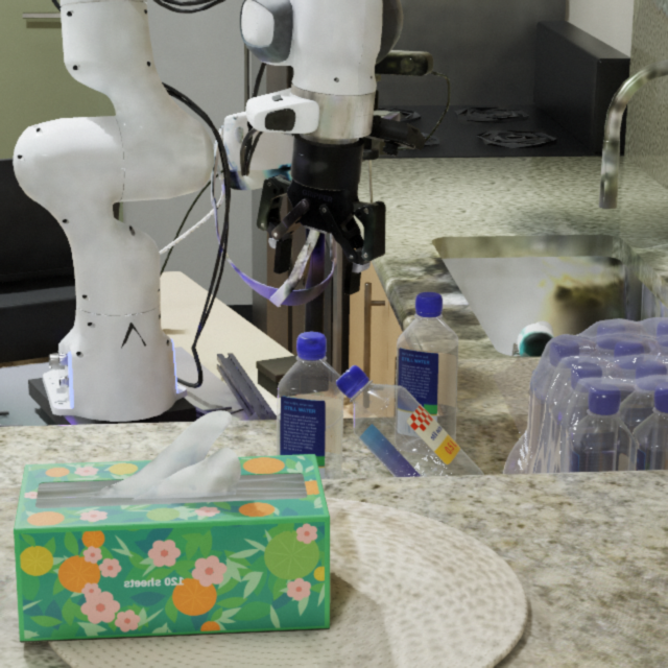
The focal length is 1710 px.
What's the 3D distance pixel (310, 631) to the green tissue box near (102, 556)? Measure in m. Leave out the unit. 0.16
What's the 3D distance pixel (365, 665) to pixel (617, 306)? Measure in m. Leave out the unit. 1.81
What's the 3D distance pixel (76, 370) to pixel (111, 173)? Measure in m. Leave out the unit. 0.27
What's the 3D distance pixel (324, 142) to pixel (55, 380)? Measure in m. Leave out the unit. 0.74
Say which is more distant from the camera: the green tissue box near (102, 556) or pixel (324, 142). pixel (324, 142)
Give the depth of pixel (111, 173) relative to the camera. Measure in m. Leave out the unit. 2.14
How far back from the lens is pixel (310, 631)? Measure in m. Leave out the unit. 1.26
